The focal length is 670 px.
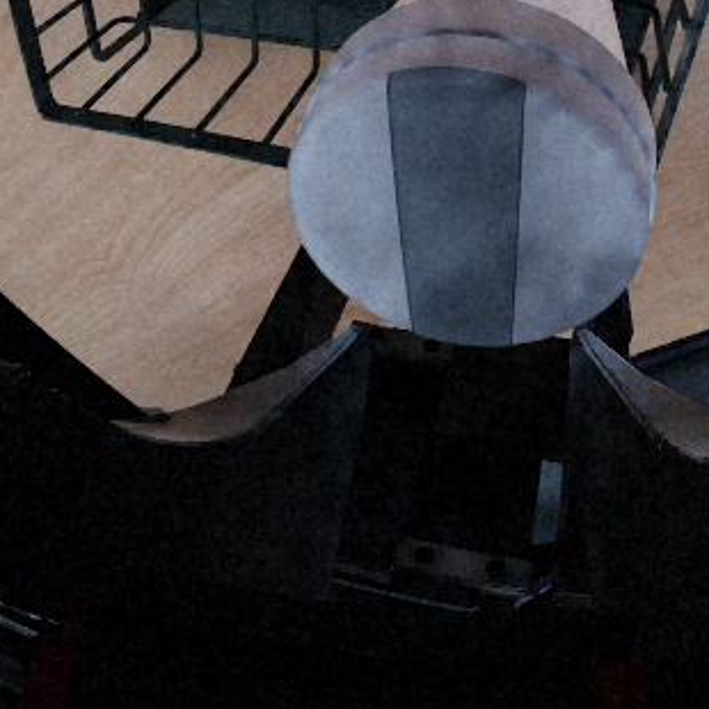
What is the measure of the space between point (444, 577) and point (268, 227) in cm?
26.9

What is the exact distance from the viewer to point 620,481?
9.8 cm

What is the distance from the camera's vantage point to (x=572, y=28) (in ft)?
0.384

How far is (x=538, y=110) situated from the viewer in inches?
4.24

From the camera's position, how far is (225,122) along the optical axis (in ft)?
1.132

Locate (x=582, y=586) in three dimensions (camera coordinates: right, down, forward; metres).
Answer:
(0.055, 0.062, 0.161)

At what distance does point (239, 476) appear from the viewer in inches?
3.29

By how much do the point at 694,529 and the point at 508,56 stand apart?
0.087 m

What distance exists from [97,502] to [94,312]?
0.554 m

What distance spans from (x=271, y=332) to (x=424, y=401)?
73 millimetres

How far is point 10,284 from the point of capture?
59.0cm

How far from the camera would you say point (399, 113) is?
116 millimetres

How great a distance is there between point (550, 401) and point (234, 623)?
195 millimetres

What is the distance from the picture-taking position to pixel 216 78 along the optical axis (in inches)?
12.72

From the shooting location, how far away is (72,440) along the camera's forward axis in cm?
5.0

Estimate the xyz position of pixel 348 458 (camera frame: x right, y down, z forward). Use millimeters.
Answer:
(-2, 22, 140)

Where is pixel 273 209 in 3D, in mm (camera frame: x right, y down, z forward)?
(-49, -84, 388)
